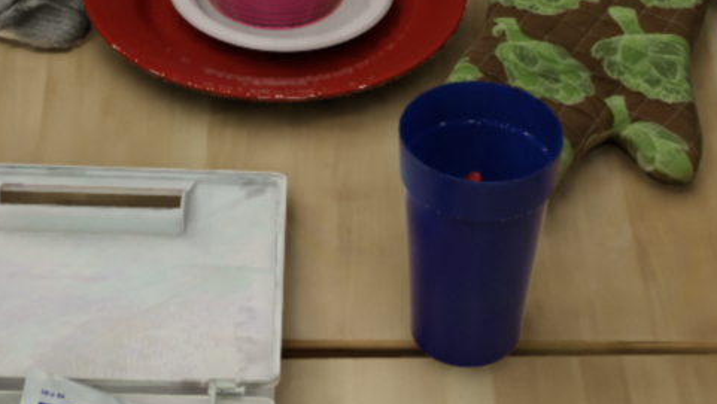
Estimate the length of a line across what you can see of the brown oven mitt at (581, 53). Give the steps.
Actual span ≈ 15.6 cm
Edge pixels: (486, 15), (695, 100)
Span in pixels = √((695 − 486)² + (100 − 15)²) = 226 px
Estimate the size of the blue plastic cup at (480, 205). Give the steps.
Actual span ≈ 16.3 cm
Edge pixels: (480, 80), (480, 366)
Span in pixels = 366 − 80 = 286 px
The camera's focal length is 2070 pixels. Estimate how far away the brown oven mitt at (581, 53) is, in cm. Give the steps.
Depth = focal length × actual span / span in pixels = 2070 × 15.6 / 226 = 142.9 cm
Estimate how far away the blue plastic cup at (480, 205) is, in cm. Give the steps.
Depth = focal length × actual span / span in pixels = 2070 × 16.3 / 286 = 118.0 cm
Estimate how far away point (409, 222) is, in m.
1.129
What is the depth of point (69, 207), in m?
1.222
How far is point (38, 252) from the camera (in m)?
1.218
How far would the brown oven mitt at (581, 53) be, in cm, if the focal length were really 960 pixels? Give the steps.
Depth = focal length × actual span / span in pixels = 960 × 15.6 / 226 = 66.3 cm
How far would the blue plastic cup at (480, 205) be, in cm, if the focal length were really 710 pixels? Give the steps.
Depth = focal length × actual span / span in pixels = 710 × 16.3 / 286 = 40.5 cm
